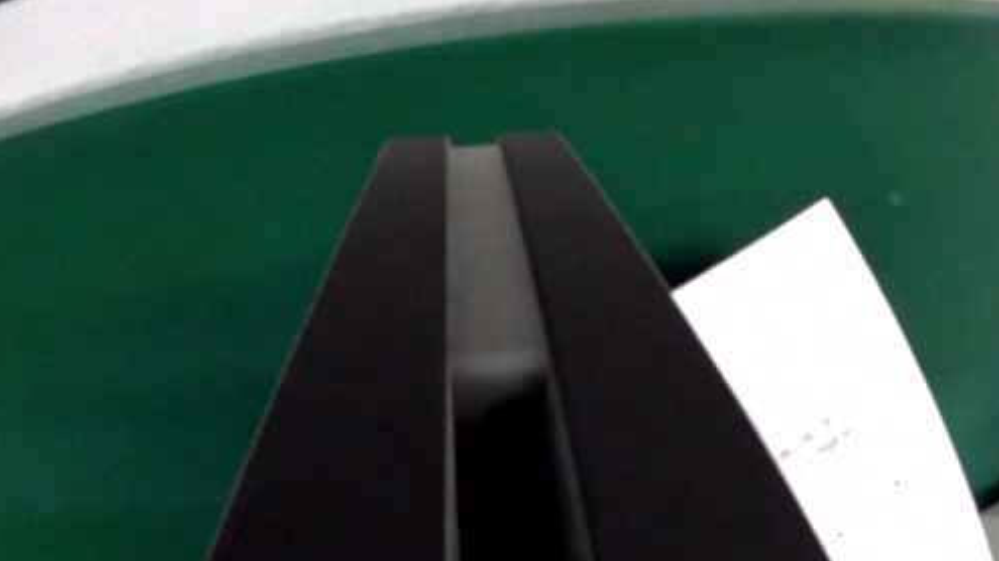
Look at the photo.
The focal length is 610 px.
Camera view: point (9, 61) left or right of the gripper? left
In the wrist camera image, does the gripper need to move up or down to point straight at point (9, 61)? up
Point (9, 61): how far in front of the fingers, along the direction the hand points? Use metres. Digits only. 0.106
